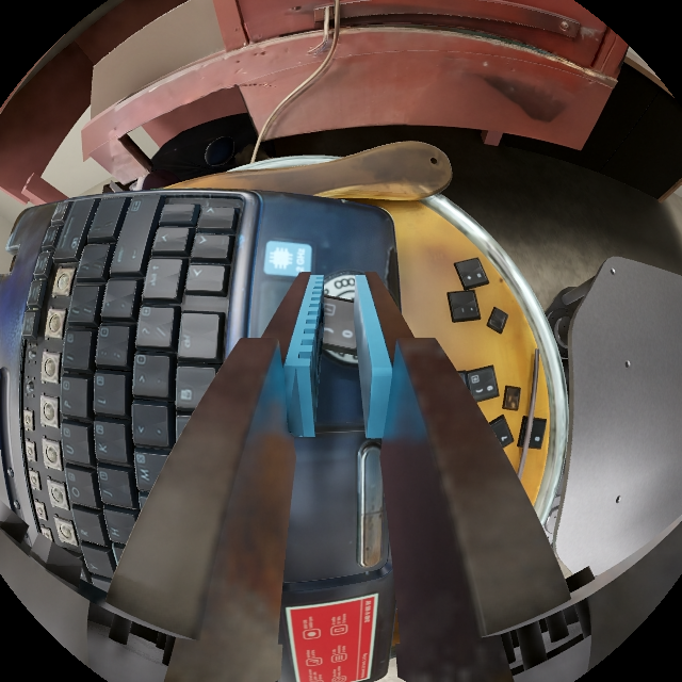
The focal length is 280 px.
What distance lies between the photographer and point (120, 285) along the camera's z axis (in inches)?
3.52

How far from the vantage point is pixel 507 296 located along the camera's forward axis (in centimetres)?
14.8

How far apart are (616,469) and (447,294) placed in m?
0.385

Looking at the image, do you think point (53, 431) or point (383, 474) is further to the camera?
point (53, 431)

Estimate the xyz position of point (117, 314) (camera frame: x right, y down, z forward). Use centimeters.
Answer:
(-8.8, -1.0, 8.8)

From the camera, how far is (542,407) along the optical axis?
5.27 inches

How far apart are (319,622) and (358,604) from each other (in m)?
0.022

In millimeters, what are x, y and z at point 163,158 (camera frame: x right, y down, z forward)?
(-577, -595, 665)

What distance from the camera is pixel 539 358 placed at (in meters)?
0.139

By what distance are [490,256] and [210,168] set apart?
35.13 inches

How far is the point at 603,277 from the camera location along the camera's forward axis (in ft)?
0.920

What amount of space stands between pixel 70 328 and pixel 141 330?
3.7 centimetres

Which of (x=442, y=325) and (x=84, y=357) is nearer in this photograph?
(x=84, y=357)

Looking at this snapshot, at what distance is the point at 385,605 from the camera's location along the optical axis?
9.9cm

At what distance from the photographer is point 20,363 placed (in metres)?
0.069

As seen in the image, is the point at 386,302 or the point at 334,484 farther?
the point at 334,484

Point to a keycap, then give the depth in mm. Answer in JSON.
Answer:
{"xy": [485, 391], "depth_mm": 138}

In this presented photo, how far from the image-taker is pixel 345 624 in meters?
0.092
